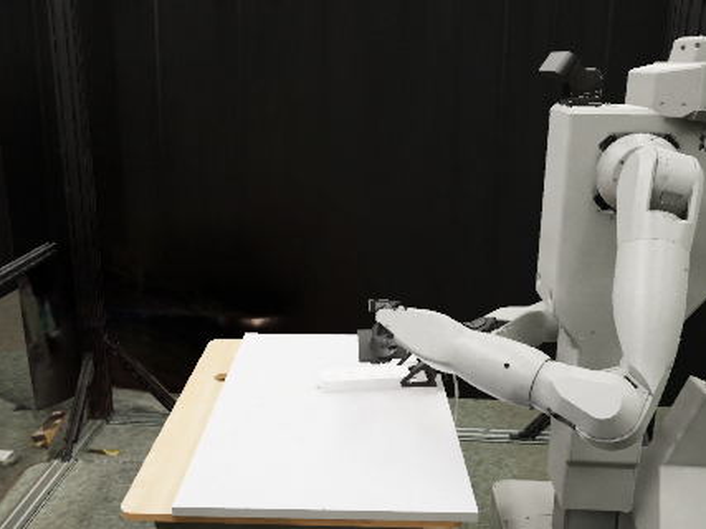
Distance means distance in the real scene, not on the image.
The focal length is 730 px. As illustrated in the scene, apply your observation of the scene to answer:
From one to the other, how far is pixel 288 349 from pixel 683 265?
0.986m

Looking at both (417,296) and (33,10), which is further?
(417,296)

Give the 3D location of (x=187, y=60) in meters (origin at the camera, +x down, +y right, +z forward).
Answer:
(-0.789, -0.639, 2.792)

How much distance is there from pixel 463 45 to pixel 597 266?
152.6cm

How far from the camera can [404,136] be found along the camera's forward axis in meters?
2.871

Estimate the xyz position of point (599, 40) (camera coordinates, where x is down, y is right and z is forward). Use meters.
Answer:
(-0.820, 0.901, 2.693)

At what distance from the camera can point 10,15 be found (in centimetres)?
251.3

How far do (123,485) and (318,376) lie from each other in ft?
3.527

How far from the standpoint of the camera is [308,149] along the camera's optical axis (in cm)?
289.4

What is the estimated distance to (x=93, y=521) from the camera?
2.201 metres

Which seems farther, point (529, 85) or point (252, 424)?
point (529, 85)

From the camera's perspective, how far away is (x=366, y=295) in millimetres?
3032

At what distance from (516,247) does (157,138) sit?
58.72 inches

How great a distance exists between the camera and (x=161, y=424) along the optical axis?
2.779 m

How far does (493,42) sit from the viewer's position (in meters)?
2.727

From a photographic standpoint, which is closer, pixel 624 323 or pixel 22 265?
pixel 624 323

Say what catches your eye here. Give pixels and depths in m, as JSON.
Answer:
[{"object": "white power strip", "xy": [374, 382], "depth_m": 1.627}, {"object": "white board", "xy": [405, 458], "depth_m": 1.357}]

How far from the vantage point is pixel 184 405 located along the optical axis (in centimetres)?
159.0
